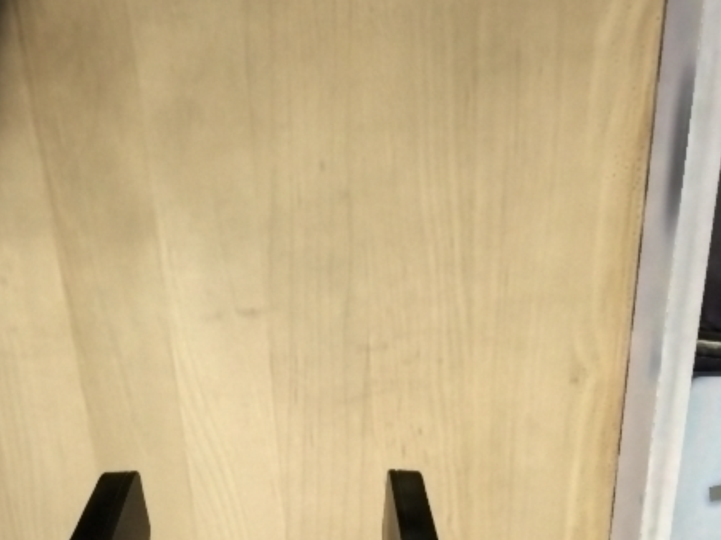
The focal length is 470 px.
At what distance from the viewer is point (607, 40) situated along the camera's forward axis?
0.602ft

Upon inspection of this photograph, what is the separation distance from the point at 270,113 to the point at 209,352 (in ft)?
0.336

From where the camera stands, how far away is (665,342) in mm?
269

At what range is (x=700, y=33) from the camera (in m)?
0.236

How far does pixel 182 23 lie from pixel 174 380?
0.472 ft

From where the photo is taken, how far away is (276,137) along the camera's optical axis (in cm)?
18.1

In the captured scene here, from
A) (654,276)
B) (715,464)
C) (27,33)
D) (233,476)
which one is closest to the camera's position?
(27,33)

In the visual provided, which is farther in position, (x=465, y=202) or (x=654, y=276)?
(x=654, y=276)

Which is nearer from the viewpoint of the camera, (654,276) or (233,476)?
(233,476)

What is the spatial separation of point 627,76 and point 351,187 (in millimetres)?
109

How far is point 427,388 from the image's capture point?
0.209m

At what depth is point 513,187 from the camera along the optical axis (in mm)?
193

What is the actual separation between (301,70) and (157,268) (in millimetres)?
97

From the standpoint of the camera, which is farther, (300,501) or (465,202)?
(300,501)

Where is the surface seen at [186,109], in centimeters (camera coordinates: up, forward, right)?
(6.2, 17.6, -6.7)

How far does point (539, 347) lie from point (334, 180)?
0.111 metres

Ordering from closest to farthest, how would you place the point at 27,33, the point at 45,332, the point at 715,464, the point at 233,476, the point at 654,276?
the point at 27,33 → the point at 45,332 → the point at 233,476 → the point at 654,276 → the point at 715,464

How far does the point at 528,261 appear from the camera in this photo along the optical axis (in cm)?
20.0

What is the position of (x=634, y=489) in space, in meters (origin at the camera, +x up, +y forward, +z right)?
(-0.131, 0.300, 0.161)

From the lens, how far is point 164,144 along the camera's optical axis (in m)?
0.178

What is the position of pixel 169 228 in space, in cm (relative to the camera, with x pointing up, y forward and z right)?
(1.7, 18.5, -7.8)

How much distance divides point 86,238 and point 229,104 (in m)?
0.080

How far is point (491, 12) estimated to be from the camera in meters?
0.178
